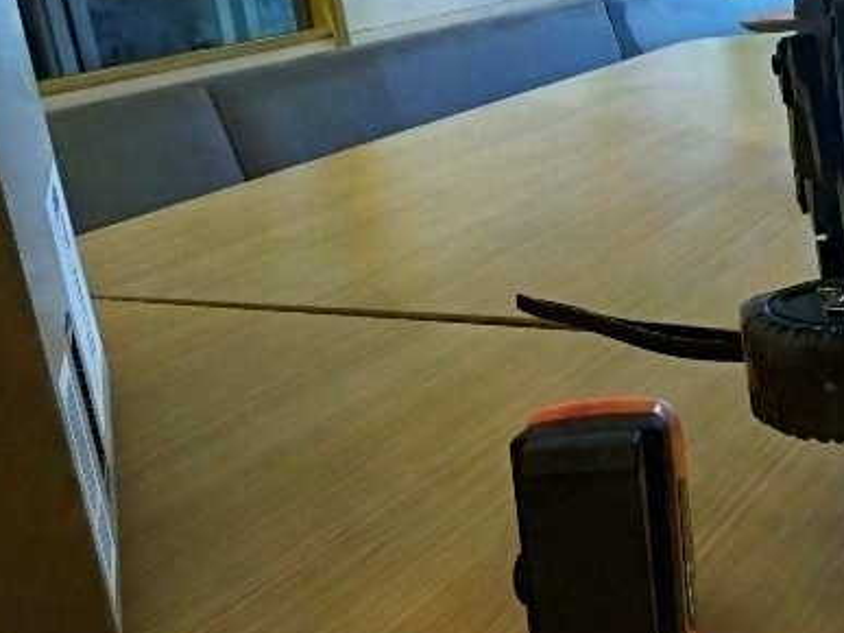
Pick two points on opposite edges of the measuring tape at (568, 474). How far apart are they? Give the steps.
Actual size ≈ 5.2 cm
Edges: (512, 570), (695, 567)
Size in pixels = √((695 − 512)² + (570 − 567)²) = 183 px
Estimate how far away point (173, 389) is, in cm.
64.9
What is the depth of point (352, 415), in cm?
57.6
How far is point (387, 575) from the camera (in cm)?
42.0
